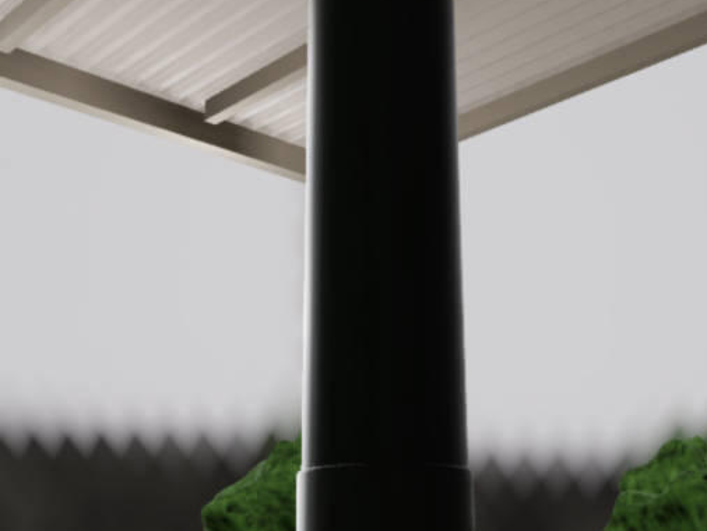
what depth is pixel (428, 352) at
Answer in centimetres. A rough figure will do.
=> 24
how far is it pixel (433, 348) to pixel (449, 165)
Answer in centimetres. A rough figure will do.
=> 5
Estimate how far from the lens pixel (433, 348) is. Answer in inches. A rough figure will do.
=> 9
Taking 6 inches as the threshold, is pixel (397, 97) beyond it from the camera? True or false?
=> true
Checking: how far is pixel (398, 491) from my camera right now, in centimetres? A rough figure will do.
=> 23
